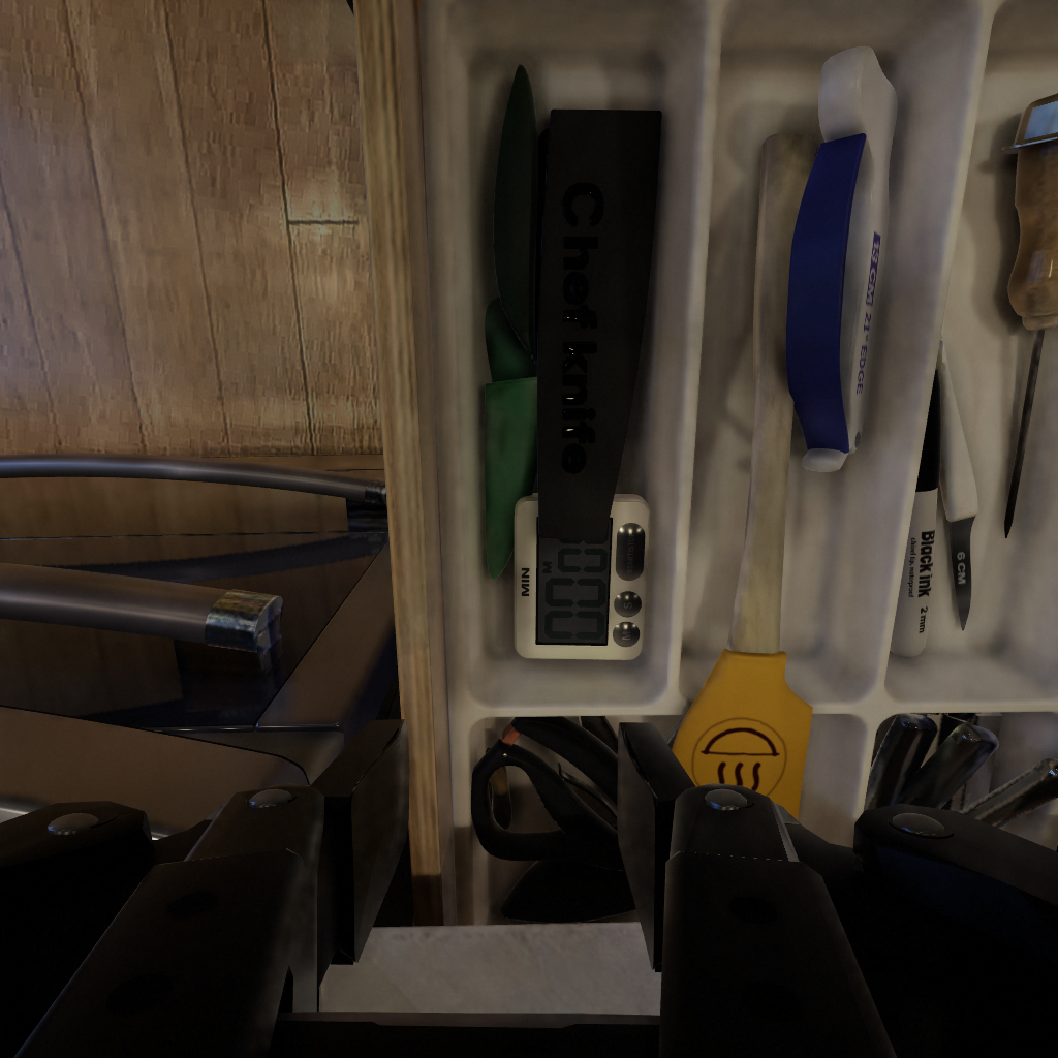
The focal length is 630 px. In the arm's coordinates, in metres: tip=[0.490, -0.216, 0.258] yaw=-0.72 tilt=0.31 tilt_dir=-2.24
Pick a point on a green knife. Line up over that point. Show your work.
Green knife: at (518, 178)
Where the gripper would land: (514, 522)
Offset right in the picture ≈ 0.002 m
Offset up in the picture ≈ 0.140 m
Picture right, in the arm's axes = (cos(yaw), sin(yaw)) = (cos(-0.72), sin(-0.72)) = (0.752, -0.659)
Picture up, in the arm's axes = (-sin(yaw), cos(yaw)) = (0.659, 0.752)
Move = offset right × picture right + offset up × picture up = 0.002 × (0.752, -0.659) + 0.140 × (0.659, 0.752) = (0.094, 0.104) m
New position = tip + move = (0.490, -0.216) + (0.094, 0.104) = (0.584, -0.112) m
Length of the move = √(0.094² + 0.104²) = 0.140 m
Lined up before the move (within 0.02 m)? 0.140 ≥ 0.02, so no
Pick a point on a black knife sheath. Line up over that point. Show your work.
Black knife sheath: at (604, 170)
Where the gripper would land: (514, 522)
Offset right in the picture ≈ 0.037 m
Offset up in the picture ≈ 0.144 m
Picture right, in the arm's axes = (cos(yaw), sin(yaw)) = (cos(-0.72), sin(-0.72)) = (0.752, -0.659)
Picture up, in the arm's axes = (-sin(yaw), cos(yaw)) = (0.659, 0.752)
Move = offset right × picture right + offset up × picture up = 0.037 × (0.752, -0.659) + 0.144 × (0.659, 0.752) = (0.123, 0.084) m
New position = tip + move = (0.490, -0.216) + (0.123, 0.084) = (0.613, -0.132) m
Length of the move = √(0.123² + 0.084²) = 0.149 m
Lined up before the move (within 0.02 m)? 0.149 ≥ 0.02, so no
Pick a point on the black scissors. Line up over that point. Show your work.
Black scissors: at (568, 740)
Where the gripper would land: (514, 522)
Offset right in the picture ≈ 0.025 m
Offset up in the picture ≈ -0.099 m
Picture right, in the arm's axes = (cos(yaw), sin(yaw)) = (cos(-0.72), sin(-0.72)) = (0.752, -0.659)
Picture up, in the arm's axes = (-sin(yaw), cos(yaw)) = (0.659, 0.752)
Move = offset right × picture right + offset up × picture up = 0.025 × (0.752, -0.659) + (-0.099) × (0.659, 0.752) = (-0.046, -0.091) m
New position = tip + move = (0.490, -0.216) + (-0.046, -0.091) = (0.444, -0.307) m
Length of the move = √((-0.046)² + (-0.091)²) = 0.102 m
Lined up before the move (within 0.02 m)? 0.102 ≥ 0.02, so no
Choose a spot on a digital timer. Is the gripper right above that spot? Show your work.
Digital timer: at (587, 598)
Where the gripper would land: (514, 522)
Offset right in the picture ≈ 0.033 m
Offset up in the picture ≈ -0.036 m
Picture right, in the arm's axes = (cos(yaw), sin(yaw)) = (cos(-0.72), sin(-0.72)) = (0.752, -0.659)
Picture up, in the arm's axes = (-sin(yaw), cos(yaw)) = (0.659, 0.752)
Move = offset right × picture right + offset up × picture up = 0.033 × (0.752, -0.659) + (-0.036) × (0.659, 0.752) = (0.001, -0.049) m
New position = tip + move = (0.490, -0.216) + (0.001, -0.049) = (0.491, -0.265) m
Length of the move = √(0.001² + (-0.049)²) = 0.049 m
Lined up (within 0.02 m)? 0.049 ≥ 0.02, so no
